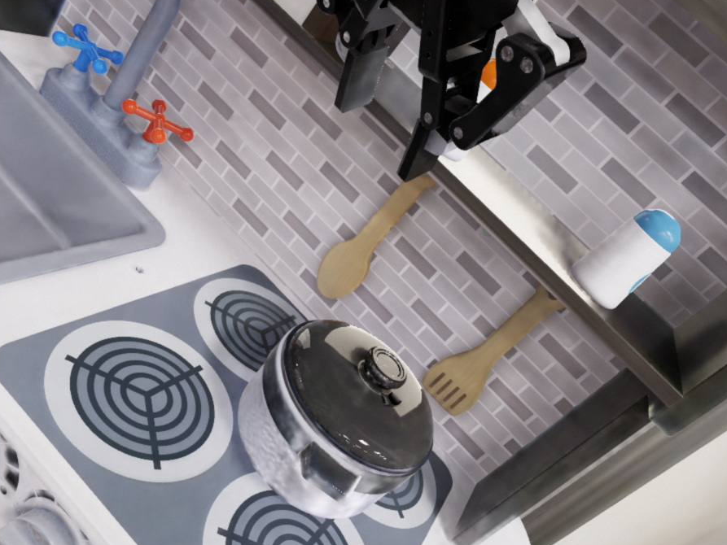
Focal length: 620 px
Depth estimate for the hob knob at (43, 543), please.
12.8 inches

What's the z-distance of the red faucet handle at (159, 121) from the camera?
19.7 inches

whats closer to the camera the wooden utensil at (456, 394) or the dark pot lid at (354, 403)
the dark pot lid

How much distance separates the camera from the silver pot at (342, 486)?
13.5 inches

